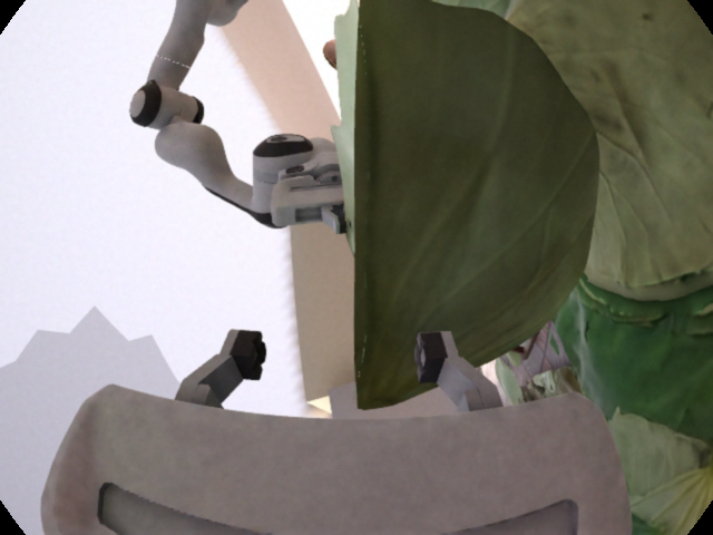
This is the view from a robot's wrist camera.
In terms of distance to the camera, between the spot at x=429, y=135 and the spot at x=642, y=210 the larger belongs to the spot at x=642, y=210.
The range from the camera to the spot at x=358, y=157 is 14.1 centimeters.
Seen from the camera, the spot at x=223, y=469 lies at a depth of 6.3 centimeters.
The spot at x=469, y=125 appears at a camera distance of 12.8 centimeters.
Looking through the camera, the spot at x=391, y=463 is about 6.8 centimeters away.
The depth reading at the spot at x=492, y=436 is 7.2 centimeters.
